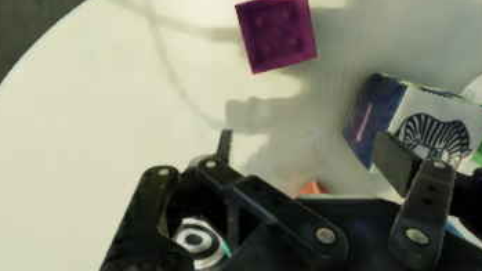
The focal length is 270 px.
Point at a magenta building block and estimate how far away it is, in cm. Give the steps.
Location: (267, 38)
Edges: (243, 39), (311, 21)
Size in pixels = √((311 - 243)² + (39 - 21)²) = 70 px
Actual size ≈ 5.4 cm
Depth = focal length × actual size / size in pixels = 270 × 5.4 / 70 = 20.8 cm
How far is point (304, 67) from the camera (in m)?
0.269
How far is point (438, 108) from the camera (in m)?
0.202
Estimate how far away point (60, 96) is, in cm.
26.8
